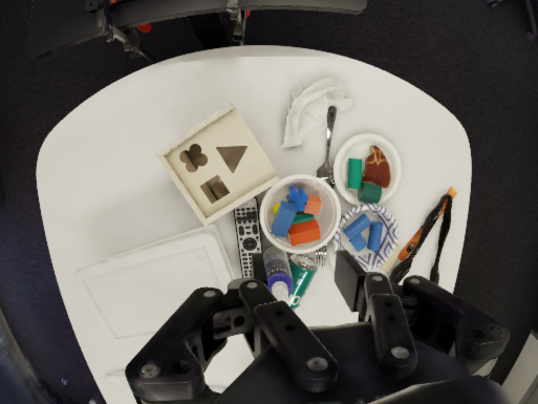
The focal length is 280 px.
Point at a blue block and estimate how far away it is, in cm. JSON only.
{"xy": [285, 207], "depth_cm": 50.8}
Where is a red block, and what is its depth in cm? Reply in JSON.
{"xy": [309, 231], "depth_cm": 53.2}
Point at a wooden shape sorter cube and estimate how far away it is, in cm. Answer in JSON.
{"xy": [244, 169], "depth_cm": 42.8}
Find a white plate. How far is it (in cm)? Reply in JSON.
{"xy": [356, 147], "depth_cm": 52.8}
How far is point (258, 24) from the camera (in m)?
1.034
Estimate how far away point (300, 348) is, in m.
0.077
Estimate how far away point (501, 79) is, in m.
1.020
